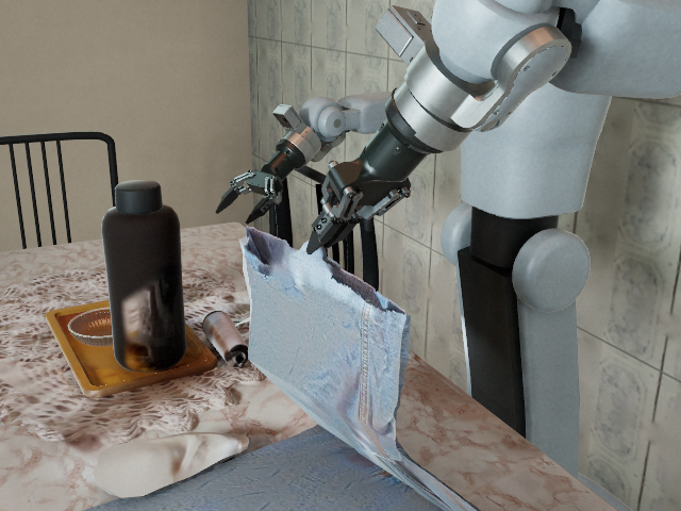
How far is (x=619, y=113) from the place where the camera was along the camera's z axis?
1.645m

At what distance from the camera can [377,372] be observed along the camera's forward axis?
75.0cm

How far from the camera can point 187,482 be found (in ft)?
3.019

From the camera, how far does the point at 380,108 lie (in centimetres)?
160.4

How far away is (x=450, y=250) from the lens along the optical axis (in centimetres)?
143.6

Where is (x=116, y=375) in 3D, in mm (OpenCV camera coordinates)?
(-345, 184, 1167)

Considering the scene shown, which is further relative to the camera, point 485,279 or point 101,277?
point 101,277

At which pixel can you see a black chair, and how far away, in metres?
[17, 138], 2.018 metres

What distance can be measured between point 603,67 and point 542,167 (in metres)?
0.619

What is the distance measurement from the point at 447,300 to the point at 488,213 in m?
1.075

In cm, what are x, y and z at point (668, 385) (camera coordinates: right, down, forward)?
(70.5, 28.0, 163.0)

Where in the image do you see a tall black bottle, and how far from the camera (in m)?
[137, 344], 1.146 m

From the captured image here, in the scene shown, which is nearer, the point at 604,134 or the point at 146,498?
the point at 146,498

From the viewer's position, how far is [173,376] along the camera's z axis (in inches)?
45.79

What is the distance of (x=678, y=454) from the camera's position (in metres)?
1.633

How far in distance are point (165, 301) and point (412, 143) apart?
61.4 centimetres

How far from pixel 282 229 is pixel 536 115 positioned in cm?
83.1

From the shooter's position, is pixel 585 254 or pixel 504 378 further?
pixel 504 378

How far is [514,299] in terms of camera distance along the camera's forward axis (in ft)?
4.313
